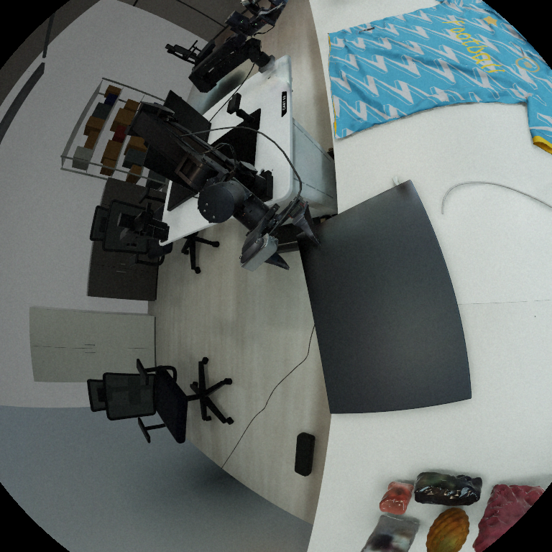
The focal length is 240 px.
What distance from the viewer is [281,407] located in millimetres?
1406

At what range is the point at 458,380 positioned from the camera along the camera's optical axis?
0.249 metres

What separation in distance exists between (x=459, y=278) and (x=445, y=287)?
3.8 centimetres

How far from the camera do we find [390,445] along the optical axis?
0.314 metres

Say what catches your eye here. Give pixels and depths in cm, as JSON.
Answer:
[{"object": "small black block", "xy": [304, 470], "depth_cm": 113.1}, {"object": "laptop", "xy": [361, 267], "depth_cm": 38.1}, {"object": "chair", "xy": [131, 400], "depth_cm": 148.2}, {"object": "dark snack bag", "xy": [431, 489], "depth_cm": 20.4}]

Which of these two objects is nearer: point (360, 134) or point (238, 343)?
point (360, 134)

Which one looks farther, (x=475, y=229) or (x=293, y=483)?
(x=293, y=483)

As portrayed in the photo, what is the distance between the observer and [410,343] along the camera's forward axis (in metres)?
0.310

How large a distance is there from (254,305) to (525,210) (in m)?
1.585

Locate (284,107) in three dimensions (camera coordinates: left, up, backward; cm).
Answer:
(-2.5, 51.7, -60.2)

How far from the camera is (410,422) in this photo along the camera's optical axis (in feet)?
0.993

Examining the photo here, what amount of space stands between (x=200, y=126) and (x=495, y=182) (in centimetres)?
102.0

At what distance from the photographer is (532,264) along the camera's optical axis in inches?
7.93

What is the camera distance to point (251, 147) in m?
0.661

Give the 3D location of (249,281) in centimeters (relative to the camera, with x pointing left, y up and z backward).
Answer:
(19.8, -4.0, -173.8)

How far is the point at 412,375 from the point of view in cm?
29.9

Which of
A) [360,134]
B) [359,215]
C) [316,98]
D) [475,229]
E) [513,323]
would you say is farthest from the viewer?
[316,98]

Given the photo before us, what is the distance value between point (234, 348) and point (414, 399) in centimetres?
162.5
